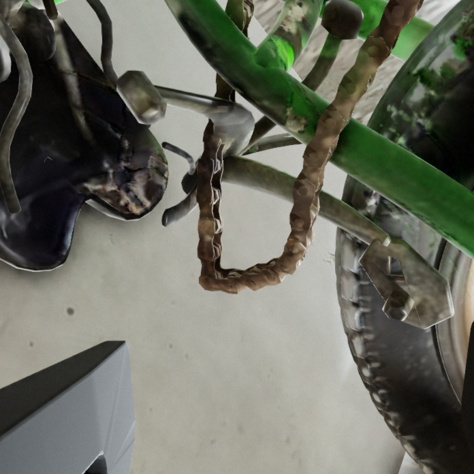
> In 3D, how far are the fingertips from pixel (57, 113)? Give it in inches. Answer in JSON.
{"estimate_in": 12.4}
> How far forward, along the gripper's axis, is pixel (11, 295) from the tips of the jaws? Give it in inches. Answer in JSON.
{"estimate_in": 8.3}
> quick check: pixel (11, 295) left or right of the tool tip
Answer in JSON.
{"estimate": "left"}
